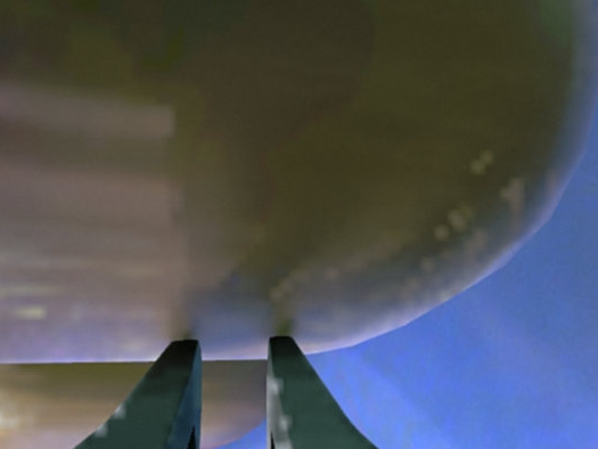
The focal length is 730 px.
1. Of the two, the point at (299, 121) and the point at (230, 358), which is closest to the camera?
The point at (299, 121).
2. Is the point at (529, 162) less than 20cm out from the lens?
Yes.
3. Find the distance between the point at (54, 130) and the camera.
Approx. 6.6cm.
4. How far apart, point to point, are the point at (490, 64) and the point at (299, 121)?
Approx. 2.3cm.
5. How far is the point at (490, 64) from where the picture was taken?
Approx. 8.2cm.
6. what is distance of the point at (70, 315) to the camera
Approx. 8.9cm.
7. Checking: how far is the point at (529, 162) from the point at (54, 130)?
Approx. 5.4cm.
